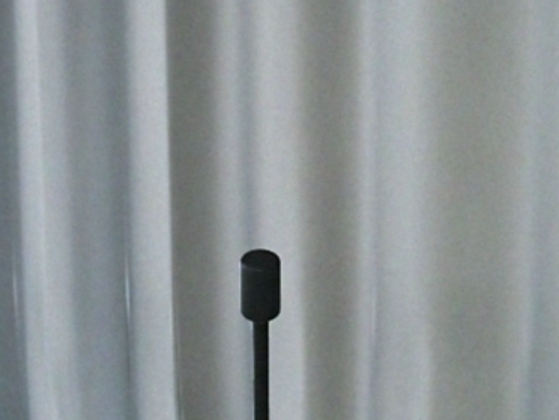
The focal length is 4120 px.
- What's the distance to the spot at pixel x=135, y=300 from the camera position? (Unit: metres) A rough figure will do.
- Approximately 5.0 m
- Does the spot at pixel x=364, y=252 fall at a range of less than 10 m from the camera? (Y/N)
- Y
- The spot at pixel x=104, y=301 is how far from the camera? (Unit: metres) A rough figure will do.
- Approximately 5.0 m
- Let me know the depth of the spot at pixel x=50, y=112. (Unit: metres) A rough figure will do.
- Approximately 4.8 m
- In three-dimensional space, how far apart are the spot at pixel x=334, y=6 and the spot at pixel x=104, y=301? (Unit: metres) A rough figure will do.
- Approximately 0.5 m
